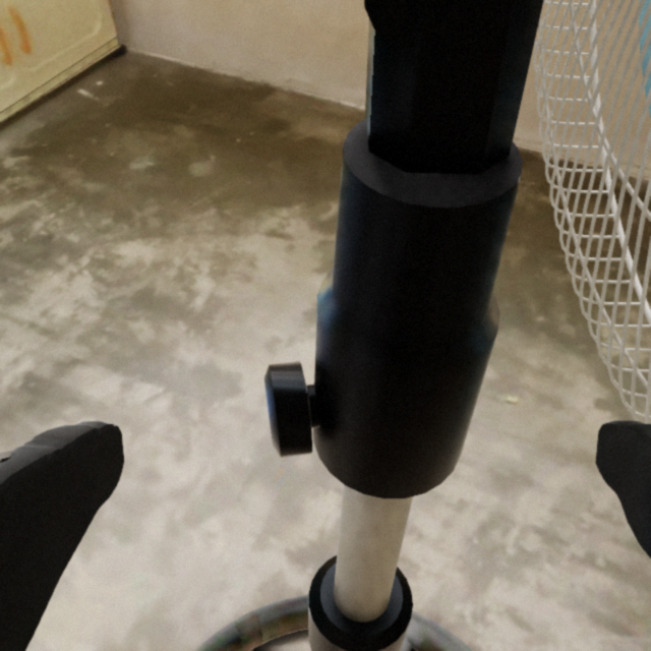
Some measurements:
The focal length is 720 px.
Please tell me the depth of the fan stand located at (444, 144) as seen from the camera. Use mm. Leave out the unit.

158

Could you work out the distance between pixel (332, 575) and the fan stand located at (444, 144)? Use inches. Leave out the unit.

10.1

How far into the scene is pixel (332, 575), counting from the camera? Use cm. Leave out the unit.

35.5

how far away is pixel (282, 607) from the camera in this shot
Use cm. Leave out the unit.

83.7

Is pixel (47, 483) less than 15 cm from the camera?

yep

